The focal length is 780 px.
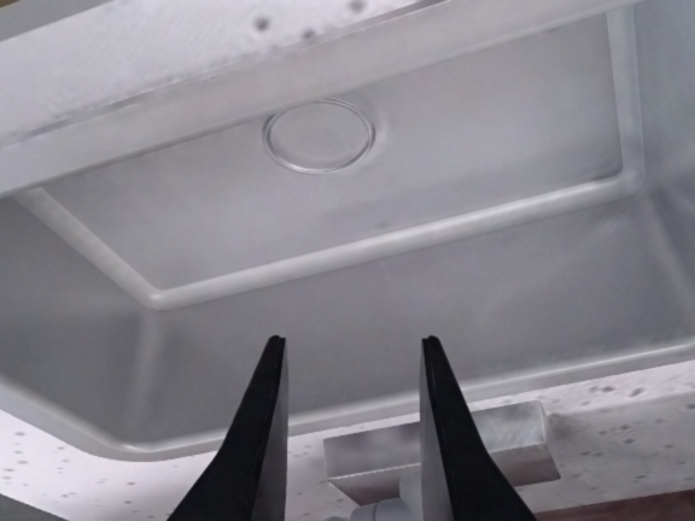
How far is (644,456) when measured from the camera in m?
0.370

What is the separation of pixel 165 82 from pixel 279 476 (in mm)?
83

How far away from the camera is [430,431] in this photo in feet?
0.408

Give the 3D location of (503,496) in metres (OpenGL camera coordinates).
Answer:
(0.021, -0.032, -0.106)

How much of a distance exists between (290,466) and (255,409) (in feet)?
0.809

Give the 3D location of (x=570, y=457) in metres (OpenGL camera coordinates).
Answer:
(0.105, -0.093, -0.366)

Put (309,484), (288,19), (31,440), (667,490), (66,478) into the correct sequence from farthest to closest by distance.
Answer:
(667,490), (309,484), (66,478), (31,440), (288,19)

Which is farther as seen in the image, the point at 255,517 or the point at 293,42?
the point at 293,42

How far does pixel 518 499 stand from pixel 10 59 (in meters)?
0.125

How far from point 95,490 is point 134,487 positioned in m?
0.018

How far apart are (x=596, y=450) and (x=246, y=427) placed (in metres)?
0.282

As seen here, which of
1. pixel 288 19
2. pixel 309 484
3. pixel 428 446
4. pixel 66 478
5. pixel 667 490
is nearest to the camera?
pixel 428 446

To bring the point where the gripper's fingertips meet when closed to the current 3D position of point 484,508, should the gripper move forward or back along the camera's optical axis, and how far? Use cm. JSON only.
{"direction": "back", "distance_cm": 3.6}

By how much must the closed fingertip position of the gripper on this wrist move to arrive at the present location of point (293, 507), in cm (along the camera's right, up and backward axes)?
(-2.9, -11.1, -26.8)

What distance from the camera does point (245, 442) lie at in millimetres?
115

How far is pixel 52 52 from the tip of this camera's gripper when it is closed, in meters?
0.084

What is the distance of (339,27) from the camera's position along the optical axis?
0.495ft

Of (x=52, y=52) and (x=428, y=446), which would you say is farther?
(x=52, y=52)

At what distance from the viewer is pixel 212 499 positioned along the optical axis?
0.349ft

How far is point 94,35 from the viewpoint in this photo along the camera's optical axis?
0.150m

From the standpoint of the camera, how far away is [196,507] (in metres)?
0.105

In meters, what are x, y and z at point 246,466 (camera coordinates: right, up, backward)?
(-0.014, -0.029, -0.111)

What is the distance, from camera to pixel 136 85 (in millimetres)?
161

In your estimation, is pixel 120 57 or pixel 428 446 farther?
pixel 120 57

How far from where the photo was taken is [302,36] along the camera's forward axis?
6.01 inches

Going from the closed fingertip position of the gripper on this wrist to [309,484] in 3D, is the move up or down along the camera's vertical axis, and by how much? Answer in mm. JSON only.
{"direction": "down", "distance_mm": 91}

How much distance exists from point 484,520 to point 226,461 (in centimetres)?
3.7
